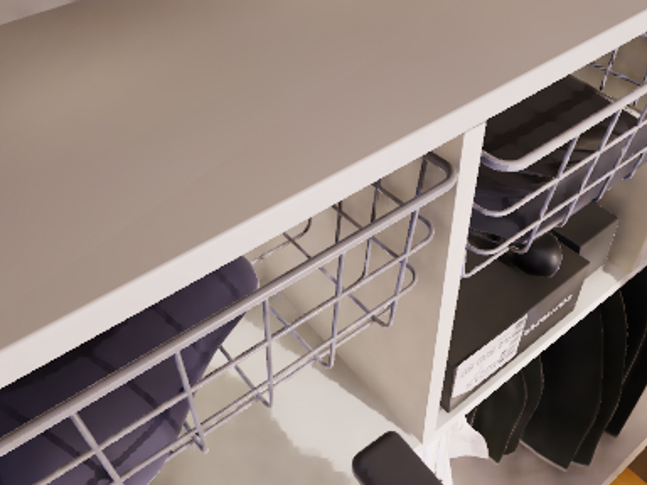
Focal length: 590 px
> Could you estimate how far the wire basket seen at column 507, row 167 is from the camera in cm?
38.0 centimetres.
> More than 60 centimetres between the camera and the point at column 305, row 108? Yes or no?
No.
> I'm wondering how far the wire basket seen at column 507, row 167 is from the point at column 235, row 169. Give it in cm.
18.1 centimetres.
> Compare the depth of the point at column 147, row 150 and the point at column 69, row 287; which is closer to the camera?
The point at column 69, row 287.
> Give the depth of the point at column 235, row 169 relative to the camera. Give it in cm.
30.5 centimetres.
> Now find how far the point at column 361, row 403 is from the point at column 305, row 108. Give it in cm.
42.3 centimetres.
> Depth comparison between the point at column 197, row 312 and the point at column 361, row 403: which is farther?
The point at column 361, row 403.
> What's the distance to the point at column 320, row 238 from the camera position in cm?
59.2 centimetres.
